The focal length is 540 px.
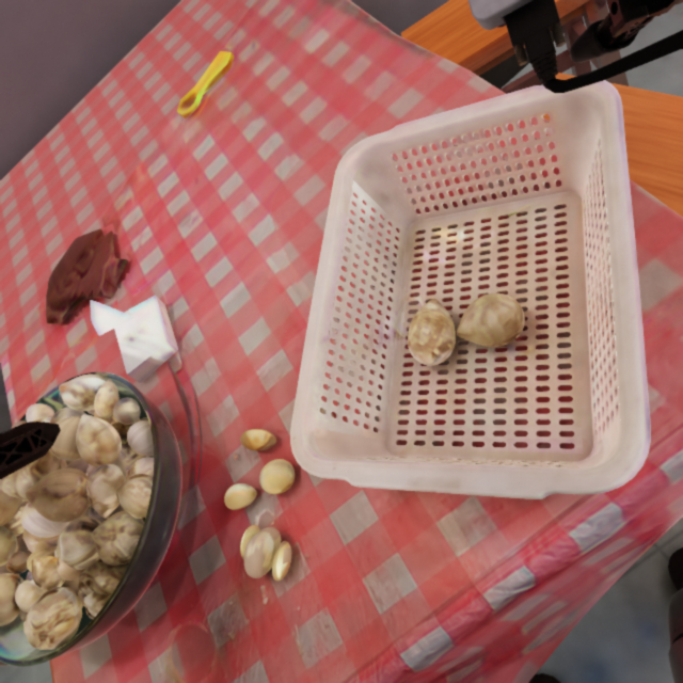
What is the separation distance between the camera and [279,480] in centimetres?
48.0

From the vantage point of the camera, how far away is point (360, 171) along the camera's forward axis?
0.498m

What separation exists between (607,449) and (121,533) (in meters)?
0.374

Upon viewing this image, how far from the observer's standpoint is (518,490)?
0.309 meters

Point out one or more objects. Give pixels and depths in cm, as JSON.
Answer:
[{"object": "perforated plastic basket", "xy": [364, 172], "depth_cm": 50.0}, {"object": "peeled clove", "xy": [238, 496], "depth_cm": 49.8}]

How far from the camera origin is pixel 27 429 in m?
0.413

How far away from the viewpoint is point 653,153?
780 millimetres

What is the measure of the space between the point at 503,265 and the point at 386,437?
0.181 metres

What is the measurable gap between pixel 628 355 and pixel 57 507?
45.7 centimetres

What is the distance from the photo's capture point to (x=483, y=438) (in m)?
0.420

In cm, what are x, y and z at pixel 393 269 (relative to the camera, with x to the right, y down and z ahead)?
(4.9, -6.8, 51.3)

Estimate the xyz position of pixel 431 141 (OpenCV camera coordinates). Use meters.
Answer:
(0.078, -0.172, 0.467)

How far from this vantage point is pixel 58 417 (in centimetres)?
54.3

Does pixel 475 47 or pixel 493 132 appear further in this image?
pixel 475 47

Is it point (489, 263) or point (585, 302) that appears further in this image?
point (489, 263)

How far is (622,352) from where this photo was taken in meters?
0.313

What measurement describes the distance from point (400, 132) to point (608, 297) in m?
0.231

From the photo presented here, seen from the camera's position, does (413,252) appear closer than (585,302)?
No
